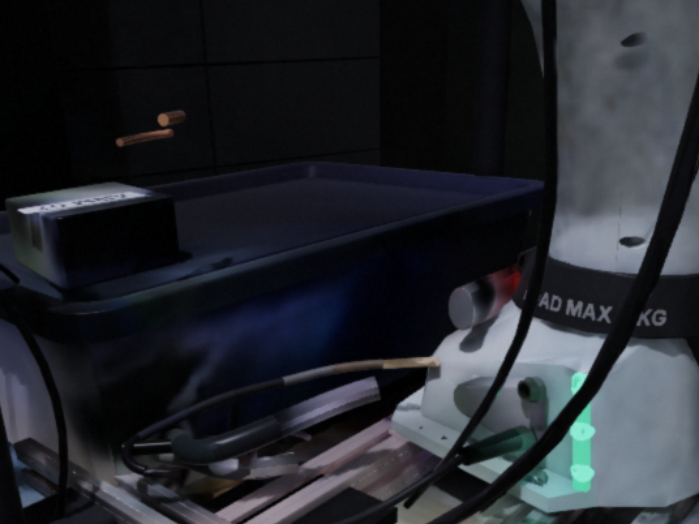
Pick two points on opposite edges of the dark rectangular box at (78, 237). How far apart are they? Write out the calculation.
Real size ≈ 13.4 cm
Opposite edges: (14, 248), (175, 222)
Size in pixels = √((175 - 14)² + (248 - 222)²) = 163 px
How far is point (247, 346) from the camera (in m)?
0.565
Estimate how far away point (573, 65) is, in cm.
39.0
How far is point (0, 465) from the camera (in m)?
0.435
